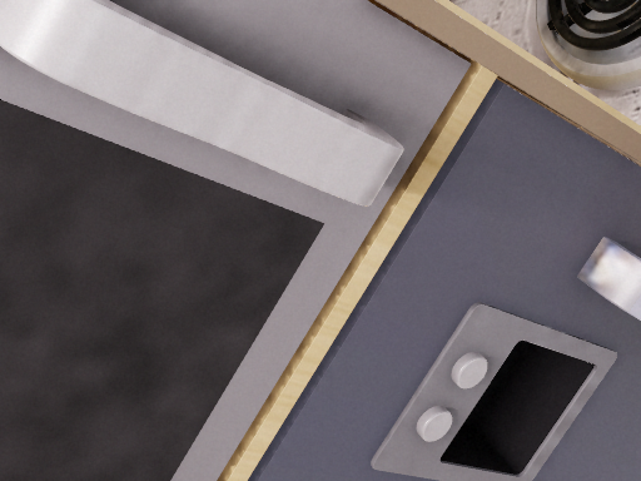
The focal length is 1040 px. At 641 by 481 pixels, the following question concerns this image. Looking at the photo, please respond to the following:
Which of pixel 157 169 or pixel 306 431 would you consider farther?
pixel 306 431

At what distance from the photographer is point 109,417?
443 mm

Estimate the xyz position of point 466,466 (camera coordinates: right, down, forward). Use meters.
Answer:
(0.084, 0.129, 0.598)

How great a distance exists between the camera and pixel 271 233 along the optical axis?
439 millimetres

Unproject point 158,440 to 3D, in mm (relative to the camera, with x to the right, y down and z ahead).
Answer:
(-72, 89, 465)

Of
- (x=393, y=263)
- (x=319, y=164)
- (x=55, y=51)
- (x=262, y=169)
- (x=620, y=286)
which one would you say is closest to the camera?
(x=55, y=51)

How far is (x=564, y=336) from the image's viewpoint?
1.909 ft

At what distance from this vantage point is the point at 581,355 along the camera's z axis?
60.0cm

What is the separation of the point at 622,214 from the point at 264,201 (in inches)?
8.92

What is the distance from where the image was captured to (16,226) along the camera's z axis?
0.376 metres

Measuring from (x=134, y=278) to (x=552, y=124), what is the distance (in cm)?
21.3

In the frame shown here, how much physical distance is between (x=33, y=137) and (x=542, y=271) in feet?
0.951

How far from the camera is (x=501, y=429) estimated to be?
0.653 m

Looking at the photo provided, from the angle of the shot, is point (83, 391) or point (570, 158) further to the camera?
point (570, 158)

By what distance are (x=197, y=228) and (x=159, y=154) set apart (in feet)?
0.129

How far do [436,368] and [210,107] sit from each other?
0.242m

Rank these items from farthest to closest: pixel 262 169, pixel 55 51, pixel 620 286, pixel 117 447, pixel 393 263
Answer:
1. pixel 620 286
2. pixel 393 263
3. pixel 117 447
4. pixel 262 169
5. pixel 55 51

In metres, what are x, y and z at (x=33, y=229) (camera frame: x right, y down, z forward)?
(-0.105, -0.004, 0.380)

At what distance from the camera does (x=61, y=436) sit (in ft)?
1.427

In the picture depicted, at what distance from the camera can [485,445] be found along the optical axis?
0.650 m

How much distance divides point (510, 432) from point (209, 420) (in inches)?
9.60

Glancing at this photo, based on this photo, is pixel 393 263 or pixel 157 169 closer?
pixel 157 169

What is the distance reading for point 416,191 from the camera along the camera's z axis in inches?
18.54
